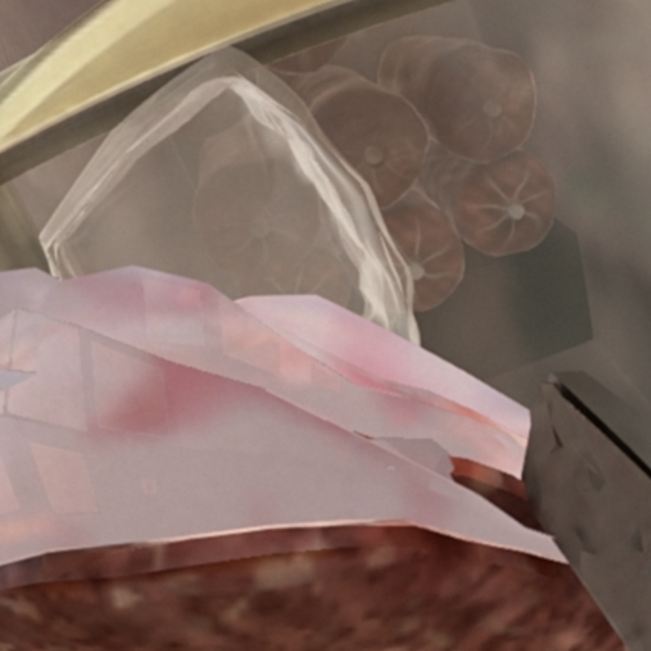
* **camera-nearest of point (286, 569) and point (321, 14):** point (286, 569)
* **line length point (485, 466) to point (570, 450):** 1.3 cm
* **3D dist point (321, 14) to point (286, 569):** 23.7 cm
* **point (391, 599) camera distance:** 6.0 cm
